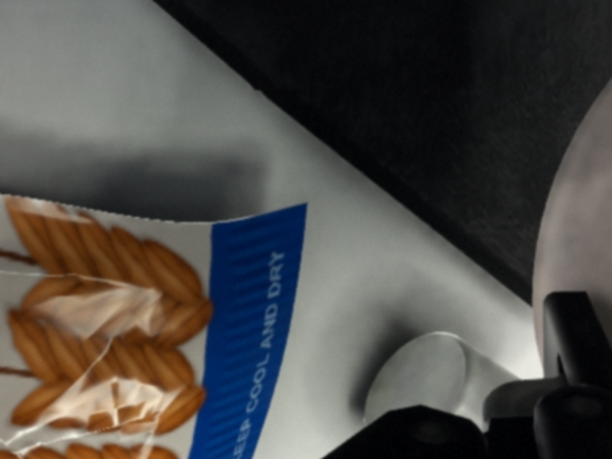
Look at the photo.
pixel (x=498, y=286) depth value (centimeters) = 30.5
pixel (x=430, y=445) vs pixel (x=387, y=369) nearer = pixel (x=430, y=445)
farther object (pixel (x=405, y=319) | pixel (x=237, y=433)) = pixel (x=405, y=319)
